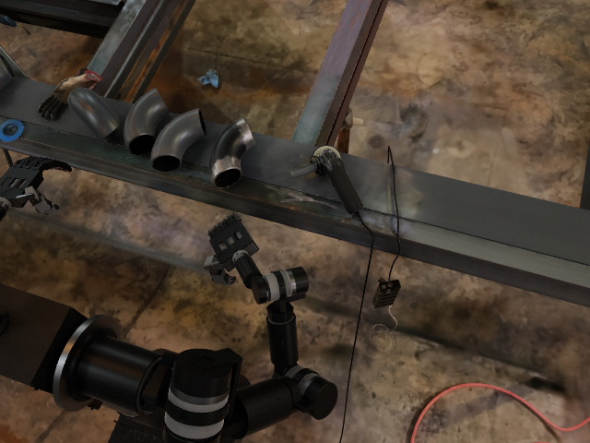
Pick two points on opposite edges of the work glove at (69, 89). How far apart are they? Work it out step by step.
Real span ~ 26.9 cm
Edge pixels: (41, 113), (92, 71)
Span in the image = sqrt((92 - 41)**2 + (113 - 71)**2) = 66 px
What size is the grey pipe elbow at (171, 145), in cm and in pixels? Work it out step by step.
Real span ~ 28.2 cm
Edge pixels: (153, 167), (201, 112)
Span in the image = sqrt((201 - 153)**2 + (167 - 112)**2) = 73 px
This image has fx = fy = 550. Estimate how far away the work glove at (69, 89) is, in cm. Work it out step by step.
Depth = focal length * real span / span in the image = 550 * 26.9 / 66 = 224.2 cm
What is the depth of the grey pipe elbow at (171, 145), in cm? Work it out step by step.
Depth = focal length * real span / span in the image = 550 * 28.2 / 73 = 212.5 cm
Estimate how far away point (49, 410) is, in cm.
291.6
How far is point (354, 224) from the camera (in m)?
1.891
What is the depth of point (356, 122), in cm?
305.7
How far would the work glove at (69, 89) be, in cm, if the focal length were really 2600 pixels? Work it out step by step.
Depth = focal length * real span / span in the image = 2600 * 26.9 / 66 = 1059.7 cm
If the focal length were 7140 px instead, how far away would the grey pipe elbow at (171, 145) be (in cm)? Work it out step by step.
Depth = focal length * real span / span in the image = 7140 * 28.2 / 73 = 2758.2 cm
